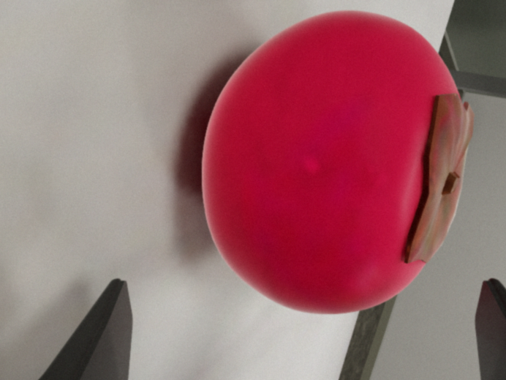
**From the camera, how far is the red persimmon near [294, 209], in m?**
0.120 metres

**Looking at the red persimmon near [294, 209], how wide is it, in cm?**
6.6 centimetres

